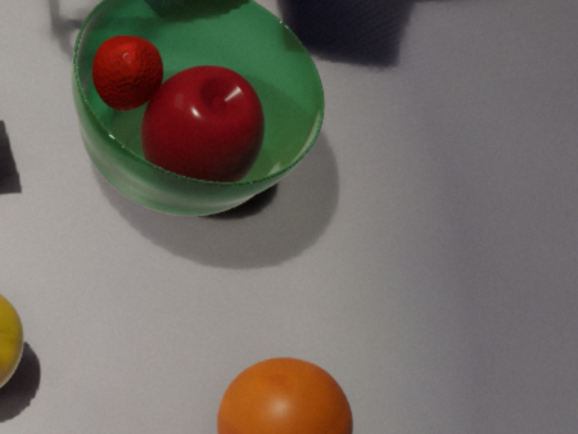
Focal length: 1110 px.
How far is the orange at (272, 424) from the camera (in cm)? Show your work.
True size ≈ 7.2 cm
Opposite edges: (217, 424), (353, 424)
Size in pixels = 353 − 217 = 136 px
Depth = focal length × true size ÷ size in pixels = 1110 × 7.2 ÷ 136 = 58.8 cm
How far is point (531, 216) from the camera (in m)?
0.75
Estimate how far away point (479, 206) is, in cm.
74.9
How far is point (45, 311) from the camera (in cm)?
64.8
